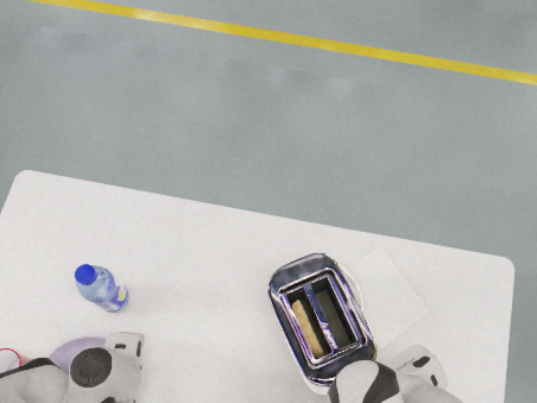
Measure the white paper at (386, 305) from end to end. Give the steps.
Actual size ≈ 18.9 cm
Edges: (355, 263), (405, 330)
Size in the image = √((405 − 355)² + (330 − 263)²) = 84 px
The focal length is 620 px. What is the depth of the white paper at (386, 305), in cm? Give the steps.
Distance = focal length × actual size ÷ size in the image = 620 × 18.9 ÷ 84 = 139.5 cm
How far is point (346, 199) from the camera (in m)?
2.227
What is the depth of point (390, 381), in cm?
86.3
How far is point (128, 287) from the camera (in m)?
1.430
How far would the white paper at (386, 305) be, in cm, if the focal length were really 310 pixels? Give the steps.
Distance = focal length × actual size ÷ size in the image = 310 × 18.9 ÷ 84 = 69.8 cm
